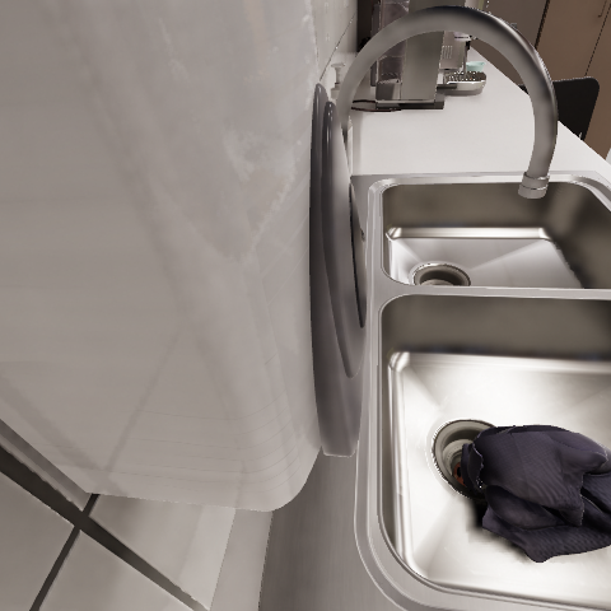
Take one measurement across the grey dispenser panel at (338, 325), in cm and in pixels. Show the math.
True size ≈ 12.7 cm
Endpoints: (338, 112), (338, 455)
Size in pixels = 455 − 112 = 343 px
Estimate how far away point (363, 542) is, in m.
0.313
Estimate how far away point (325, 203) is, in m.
0.097
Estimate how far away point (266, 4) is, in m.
0.066
